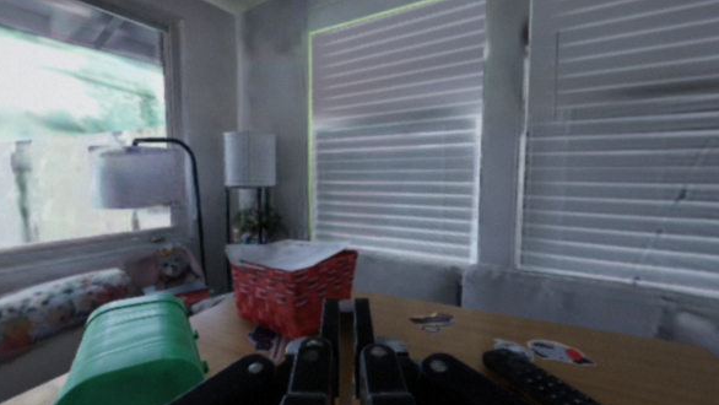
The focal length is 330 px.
Q1. What's the depth to the arc lamp near [126, 187]?
1. 125.0 centimetres 2. 77.4 centimetres
A1. 1

Q2. Find the distance between the white paper near [297, 257] and the camera.
1. 45.2 centimetres 2. 32.0 centimetres
A2. 1

Q3. Camera distance of pixel [136, 284]?
1. 510.5 centimetres 2. 340.7 centimetres 3. 227.4 centimetres 4. 151.7 centimetres
A3. 4

Q4. How far does the camera sit from the potted plant near [252, 235]?
1. 89.3 centimetres 2. 948.3 centimetres 3. 196.3 centimetres 4. 431.5 centimetres
A4. 3

Q5. How far does the potted plant near [252, 235] sit from the stuffed animal near [171, 265]?
1. 149.1 centimetres 2. 50.1 centimetres 3. 103.7 centimetres 4. 72.1 centimetres
A5. 2

Q6. closer to camera: the black remote near [558, 399] or the shelf lamp near [250, 157]?
1. the black remote 2. the shelf lamp
A6. 1

Q7. Pixel [114, 163] or the stuffed animal near [171, 265]: which one is farther away from the camera?
1. pixel [114, 163] 2. the stuffed animal near [171, 265]
A7. 2

